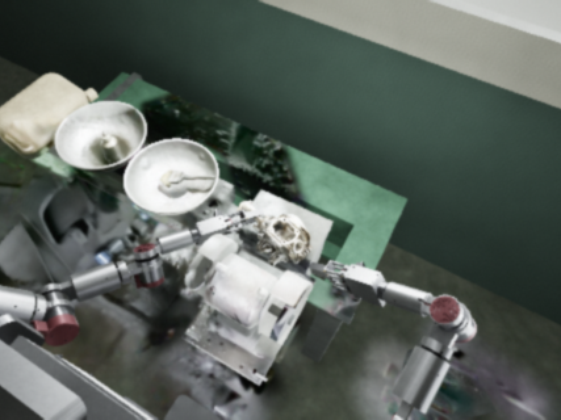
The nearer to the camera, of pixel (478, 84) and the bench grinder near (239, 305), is the bench grinder near (239, 305).
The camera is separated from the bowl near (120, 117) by 1.60 metres.
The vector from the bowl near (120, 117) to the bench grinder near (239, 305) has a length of 0.97 metres.
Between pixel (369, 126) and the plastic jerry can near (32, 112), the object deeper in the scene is pixel (369, 126).
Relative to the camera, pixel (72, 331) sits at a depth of 0.96 metres.
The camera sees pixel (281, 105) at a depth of 2.07 metres.
